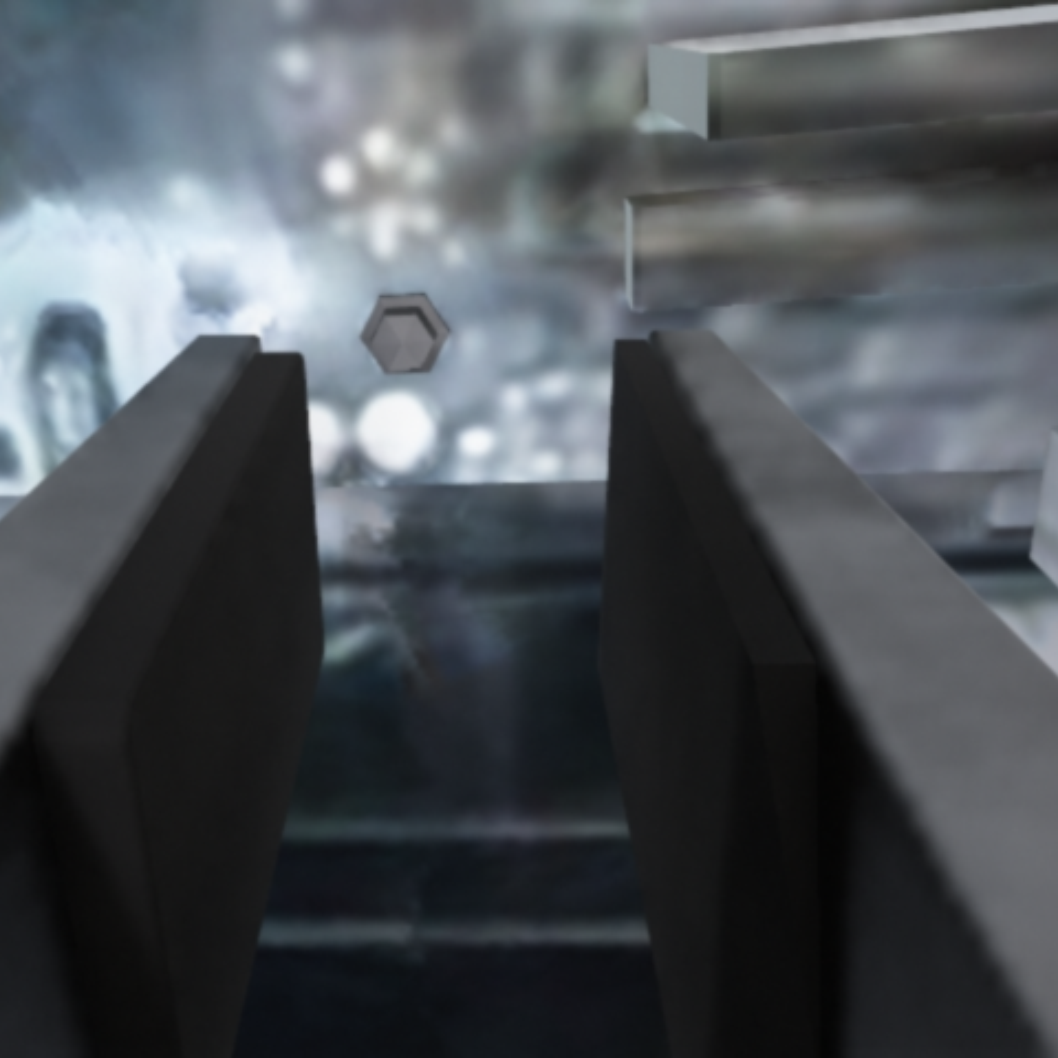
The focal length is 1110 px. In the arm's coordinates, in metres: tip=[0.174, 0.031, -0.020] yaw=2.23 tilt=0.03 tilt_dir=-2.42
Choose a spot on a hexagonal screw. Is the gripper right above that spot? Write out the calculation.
Hexagonal screw: pixel (411, 347)
Going straight down, the gripper lands at: (459, 410)
Offset right in the image ≈ -0.004 m
Offset up in the image ≈ 0.006 m
Image right, in the arm's axes = (cos(yaw), sin(yaw)) = (cos(2.23), sin(2.23)) = (-0.612, 0.790)
Image up, in the arm's axes = (-sin(yaw), cos(yaw)) = (-0.790, -0.612)
Move = offset right · image right + offset up · image up = -0.004 · (-0.612, 0.790) + 0.006 · (-0.790, -0.612) = (-0.002, -0.007) m
Target = tip + move = (0.174, 0.031) + (-0.002, -0.007) = (0.172, 0.024) m
Distance to move = √((-0.002)² + (-0.007)²) = 0.007 m
Lined up (within 0.02 m)? 0.007 < 0.02, so yes
